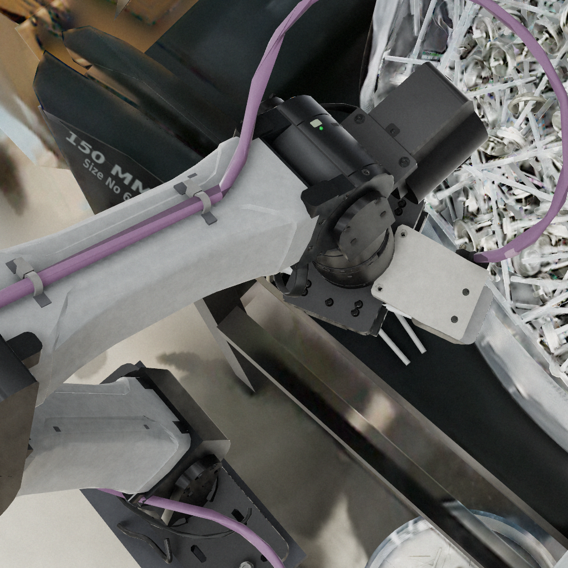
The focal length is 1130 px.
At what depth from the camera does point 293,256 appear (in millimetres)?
591

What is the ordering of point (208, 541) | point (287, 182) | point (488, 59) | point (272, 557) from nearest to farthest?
1. point (287, 182)
2. point (272, 557)
3. point (208, 541)
4. point (488, 59)

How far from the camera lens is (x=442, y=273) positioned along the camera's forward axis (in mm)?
754

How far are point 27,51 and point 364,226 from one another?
0.861m

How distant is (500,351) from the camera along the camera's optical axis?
870 mm

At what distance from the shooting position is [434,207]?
93.9 centimetres

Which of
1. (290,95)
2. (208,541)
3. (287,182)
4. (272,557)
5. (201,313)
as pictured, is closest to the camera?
(287,182)

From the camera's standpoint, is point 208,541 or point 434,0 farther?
point 434,0

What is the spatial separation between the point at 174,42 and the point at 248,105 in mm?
476

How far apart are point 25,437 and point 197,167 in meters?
0.160

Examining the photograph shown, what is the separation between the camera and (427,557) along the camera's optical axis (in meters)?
1.517

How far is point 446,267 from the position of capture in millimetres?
755

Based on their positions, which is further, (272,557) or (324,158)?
(272,557)

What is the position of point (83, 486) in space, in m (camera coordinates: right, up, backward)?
(-0.118, -0.119, -0.666)

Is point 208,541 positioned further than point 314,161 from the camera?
Yes

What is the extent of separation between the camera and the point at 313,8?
3.386 feet

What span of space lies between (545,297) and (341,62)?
0.281m

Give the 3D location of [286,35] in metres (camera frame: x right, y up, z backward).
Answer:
(0.002, 0.225, -1.026)

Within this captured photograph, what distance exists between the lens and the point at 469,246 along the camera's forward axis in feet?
2.949

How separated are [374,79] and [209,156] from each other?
406 millimetres

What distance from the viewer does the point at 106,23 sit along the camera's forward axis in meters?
1.198

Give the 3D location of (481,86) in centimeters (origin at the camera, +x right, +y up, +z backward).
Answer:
(16.2, 16.2, -92.9)

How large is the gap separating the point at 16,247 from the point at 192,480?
0.284 metres
